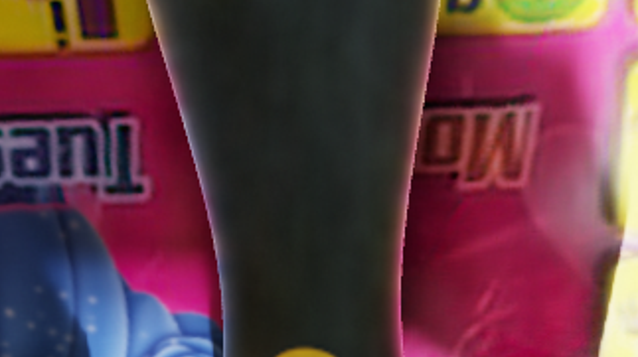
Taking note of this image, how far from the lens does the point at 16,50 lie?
77 millimetres

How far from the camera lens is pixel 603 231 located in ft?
0.252

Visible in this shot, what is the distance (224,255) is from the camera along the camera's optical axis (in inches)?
2.48

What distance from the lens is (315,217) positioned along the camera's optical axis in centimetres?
5.6

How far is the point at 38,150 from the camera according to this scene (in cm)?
8.0

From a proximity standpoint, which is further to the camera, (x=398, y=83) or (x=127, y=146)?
(x=127, y=146)

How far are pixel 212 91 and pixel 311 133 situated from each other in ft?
0.037

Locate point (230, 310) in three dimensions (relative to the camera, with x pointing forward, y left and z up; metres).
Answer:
(0.065, 0.011, -0.017)

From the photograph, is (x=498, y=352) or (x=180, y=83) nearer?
(x=180, y=83)

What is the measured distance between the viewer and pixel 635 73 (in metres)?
0.071

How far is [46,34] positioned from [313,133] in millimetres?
49

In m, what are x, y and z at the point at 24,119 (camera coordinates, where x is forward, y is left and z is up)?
(0.079, 0.044, 0.009)

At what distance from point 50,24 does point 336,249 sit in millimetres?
54

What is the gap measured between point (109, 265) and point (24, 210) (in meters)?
0.015

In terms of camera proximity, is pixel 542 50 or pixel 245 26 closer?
pixel 245 26

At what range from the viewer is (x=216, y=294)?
3.30 inches

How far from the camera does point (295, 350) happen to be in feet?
0.202

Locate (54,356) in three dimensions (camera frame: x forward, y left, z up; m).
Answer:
(0.088, 0.045, -0.030)

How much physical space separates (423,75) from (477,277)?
3.9 cm

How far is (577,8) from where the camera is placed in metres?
0.070
